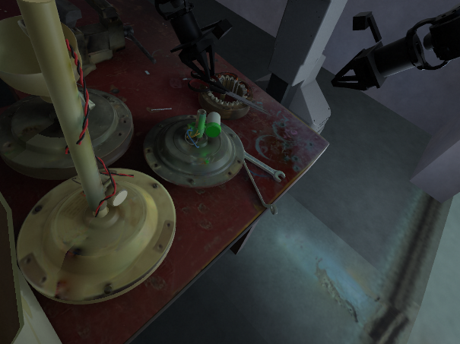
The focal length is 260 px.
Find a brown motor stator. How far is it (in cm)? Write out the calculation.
Position in the image: (234, 108)
Opposite edges: (198, 98), (244, 115)
Apparent span = sqrt((244 - 198)**2 + (115 - 98)**2) = 49 px
True span ~ 12.9 cm
Depth = focal length * true span / apparent span = 260 * 12.9 / 49 = 68.4 cm
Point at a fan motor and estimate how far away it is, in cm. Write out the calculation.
Position in the image: (203, 143)
Opposite edges: (147, 163), (240, 139)
Apparent span = sqrt((240 - 147)**2 + (163 - 139)**2) = 96 px
True span ~ 20.3 cm
Depth = focal length * true span / apparent span = 260 * 20.3 / 96 = 55.0 cm
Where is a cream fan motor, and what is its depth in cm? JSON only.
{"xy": [83, 232], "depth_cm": 35.7}
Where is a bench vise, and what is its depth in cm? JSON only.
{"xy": [112, 29], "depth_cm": 70.1}
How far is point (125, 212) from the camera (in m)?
0.390
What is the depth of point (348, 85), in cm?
55.3
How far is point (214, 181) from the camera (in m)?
0.490
